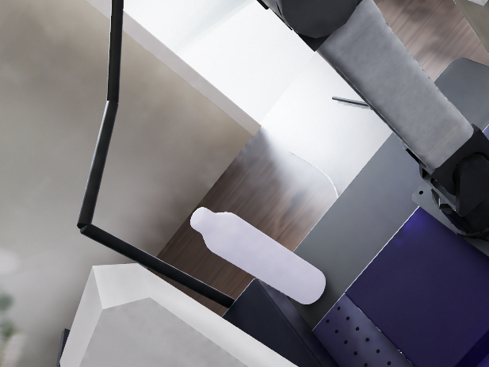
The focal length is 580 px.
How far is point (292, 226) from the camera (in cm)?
214.6
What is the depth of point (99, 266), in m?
0.17
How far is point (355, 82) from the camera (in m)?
0.50
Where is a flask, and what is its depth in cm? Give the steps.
Pixel: (260, 254)
Opposite edges: (247, 271), (267, 236)
Span in the image = sqrt((267 - 247)**2 + (271 - 236)**2) = 40 px
True span ~ 5.8 cm
Depth = focal length * true span / span in the image = 580 * 5.8 / 40 = 84.1 cm
